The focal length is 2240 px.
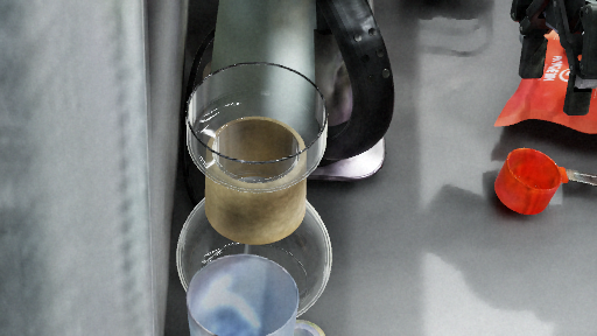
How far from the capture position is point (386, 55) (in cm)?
186.0

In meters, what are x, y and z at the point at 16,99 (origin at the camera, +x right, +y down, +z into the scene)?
(-0.189, -0.046, 1.503)

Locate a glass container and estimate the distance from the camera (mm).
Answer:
(267,149), 1854 mm

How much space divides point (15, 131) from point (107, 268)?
0.503ft

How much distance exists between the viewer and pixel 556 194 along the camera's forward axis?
79.22 inches

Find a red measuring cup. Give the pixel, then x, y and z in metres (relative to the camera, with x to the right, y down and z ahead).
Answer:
[531, 181], at (0.209, 0.012, 2.015)

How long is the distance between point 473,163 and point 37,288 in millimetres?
530

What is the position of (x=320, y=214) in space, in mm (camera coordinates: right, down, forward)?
(19, 41, 1988)

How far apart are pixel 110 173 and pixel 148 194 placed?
3.3 cm

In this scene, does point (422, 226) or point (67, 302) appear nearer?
point (67, 302)

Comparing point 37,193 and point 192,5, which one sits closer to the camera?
point 37,193

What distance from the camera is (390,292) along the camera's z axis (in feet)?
6.330

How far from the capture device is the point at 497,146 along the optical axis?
2.050 metres

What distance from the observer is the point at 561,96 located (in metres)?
2.033

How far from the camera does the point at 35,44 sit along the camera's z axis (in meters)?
1.466

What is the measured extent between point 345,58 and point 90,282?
0.338 metres

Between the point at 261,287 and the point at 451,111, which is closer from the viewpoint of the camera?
the point at 261,287

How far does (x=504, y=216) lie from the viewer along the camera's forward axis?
1.992 metres

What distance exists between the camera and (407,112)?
2.077m
